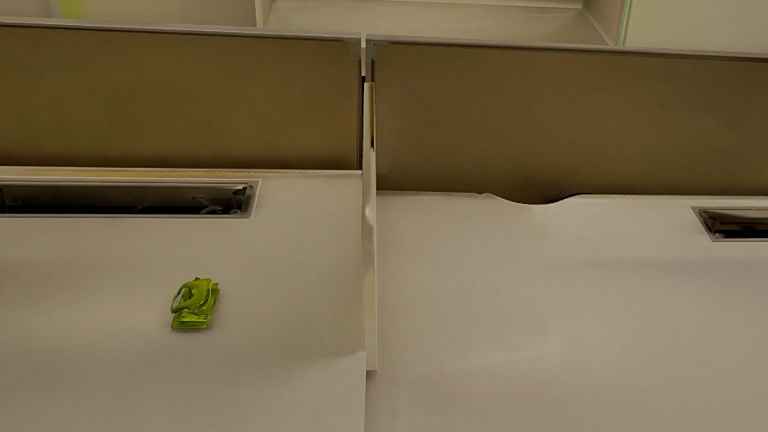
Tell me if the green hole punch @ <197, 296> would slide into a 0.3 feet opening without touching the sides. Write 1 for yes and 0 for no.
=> 1
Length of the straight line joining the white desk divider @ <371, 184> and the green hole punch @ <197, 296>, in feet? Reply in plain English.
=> Around 1 foot, point to point.
